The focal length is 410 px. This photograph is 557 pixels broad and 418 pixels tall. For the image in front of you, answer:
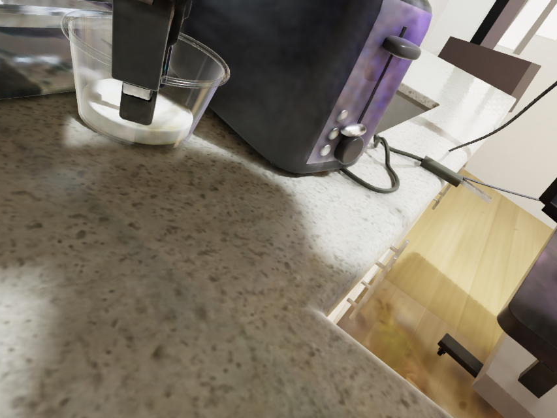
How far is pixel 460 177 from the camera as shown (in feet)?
1.842

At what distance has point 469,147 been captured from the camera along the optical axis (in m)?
0.773

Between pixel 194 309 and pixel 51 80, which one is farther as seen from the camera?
pixel 51 80

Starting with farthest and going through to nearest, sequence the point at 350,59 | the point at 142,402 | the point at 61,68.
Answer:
the point at 61,68 → the point at 350,59 → the point at 142,402

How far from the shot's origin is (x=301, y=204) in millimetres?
377

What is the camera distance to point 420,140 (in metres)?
0.686

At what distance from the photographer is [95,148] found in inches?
12.96

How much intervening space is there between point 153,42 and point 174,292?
0.140 meters

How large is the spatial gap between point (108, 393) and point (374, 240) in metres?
0.256

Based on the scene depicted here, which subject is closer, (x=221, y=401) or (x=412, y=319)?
(x=221, y=401)

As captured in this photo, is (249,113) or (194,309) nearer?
(194,309)

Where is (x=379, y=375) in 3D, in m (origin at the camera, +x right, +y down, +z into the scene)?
(0.063, 0.103, 0.250)

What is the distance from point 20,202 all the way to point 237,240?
0.138 meters

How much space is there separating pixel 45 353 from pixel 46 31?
1.286 ft

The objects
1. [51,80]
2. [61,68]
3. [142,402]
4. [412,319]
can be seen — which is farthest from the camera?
[412,319]

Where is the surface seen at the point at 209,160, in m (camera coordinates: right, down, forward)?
(-0.063, -0.045, 0.379)

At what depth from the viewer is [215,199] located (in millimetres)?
334

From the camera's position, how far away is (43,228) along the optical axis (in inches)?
9.77

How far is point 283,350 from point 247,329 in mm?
25

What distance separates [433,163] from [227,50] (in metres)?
0.324

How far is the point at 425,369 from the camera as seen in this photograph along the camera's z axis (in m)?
1.485

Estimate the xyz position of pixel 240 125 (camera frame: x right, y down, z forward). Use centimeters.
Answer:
(-3.8, -8.5, 41.9)

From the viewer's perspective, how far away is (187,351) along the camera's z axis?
0.217 metres
